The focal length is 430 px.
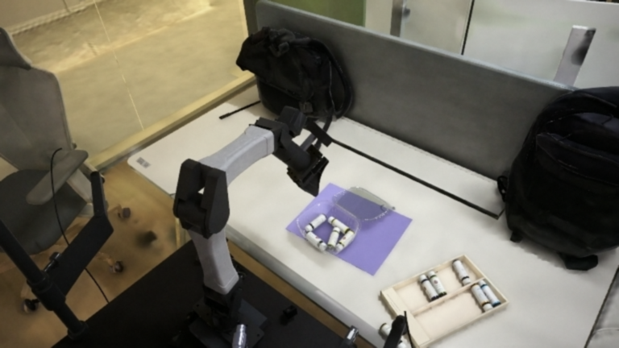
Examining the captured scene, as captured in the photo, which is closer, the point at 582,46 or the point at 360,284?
the point at 360,284

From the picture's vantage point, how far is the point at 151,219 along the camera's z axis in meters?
2.469

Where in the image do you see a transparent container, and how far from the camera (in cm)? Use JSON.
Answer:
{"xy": [341, 207], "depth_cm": 138.2}

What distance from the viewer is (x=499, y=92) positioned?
53.02 inches

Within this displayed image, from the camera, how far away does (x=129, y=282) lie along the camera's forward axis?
2.154 m

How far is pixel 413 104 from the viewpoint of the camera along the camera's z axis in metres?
1.594

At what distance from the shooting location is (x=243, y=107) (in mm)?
1962

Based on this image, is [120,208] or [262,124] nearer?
[262,124]

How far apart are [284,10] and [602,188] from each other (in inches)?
50.89

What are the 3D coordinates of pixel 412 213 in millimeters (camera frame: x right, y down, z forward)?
(339, 129, 1430)

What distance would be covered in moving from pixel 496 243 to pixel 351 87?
818mm

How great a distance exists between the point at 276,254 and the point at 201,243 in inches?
19.23

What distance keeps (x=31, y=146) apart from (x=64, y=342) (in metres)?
1.300

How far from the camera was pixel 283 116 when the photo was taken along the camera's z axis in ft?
3.406

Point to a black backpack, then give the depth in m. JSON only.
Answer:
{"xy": [297, 72], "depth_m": 1.681}

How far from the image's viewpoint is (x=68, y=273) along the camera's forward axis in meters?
1.030

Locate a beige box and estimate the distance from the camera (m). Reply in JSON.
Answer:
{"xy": [439, 323], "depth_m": 1.133}

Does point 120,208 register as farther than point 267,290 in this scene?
Yes

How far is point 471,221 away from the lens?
1.388m

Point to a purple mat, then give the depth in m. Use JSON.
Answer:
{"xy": [368, 242], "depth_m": 1.344}

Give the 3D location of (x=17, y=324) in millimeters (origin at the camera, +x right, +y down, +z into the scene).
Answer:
(-1356, 697, 2011)
